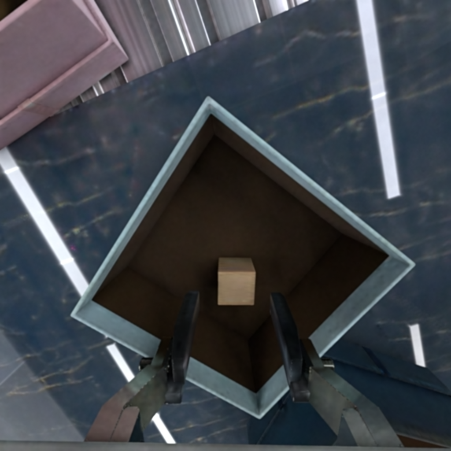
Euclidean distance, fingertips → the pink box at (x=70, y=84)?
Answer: 19.2 cm away.
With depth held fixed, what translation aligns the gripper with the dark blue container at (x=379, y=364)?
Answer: Roughly 14.0 cm right and 8.9 cm down.
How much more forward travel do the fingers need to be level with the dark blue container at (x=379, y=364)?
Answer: Approx. 2.8 cm.
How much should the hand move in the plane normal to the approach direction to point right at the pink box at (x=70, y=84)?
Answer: To line the gripper up with the pink box at (x=70, y=84) in its own frame, it should move 11.6 cm left and 14.8 cm up.
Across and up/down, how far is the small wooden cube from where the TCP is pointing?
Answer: Move the gripper 0.2 cm left and 0.7 cm up.
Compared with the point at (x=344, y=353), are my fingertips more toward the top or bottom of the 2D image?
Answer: The fingertips are nearer the top of the 2D image than the point at (x=344, y=353).
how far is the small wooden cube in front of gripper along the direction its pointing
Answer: Around 1.7 cm to go.
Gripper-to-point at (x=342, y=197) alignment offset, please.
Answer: That's 9.7 cm right and 6.7 cm up.
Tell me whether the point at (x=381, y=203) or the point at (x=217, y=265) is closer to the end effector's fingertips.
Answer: I'd say the point at (x=217, y=265).
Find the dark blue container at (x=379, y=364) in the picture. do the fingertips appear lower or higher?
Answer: The fingertips are higher in the picture.
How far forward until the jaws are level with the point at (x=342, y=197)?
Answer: About 5.5 cm.
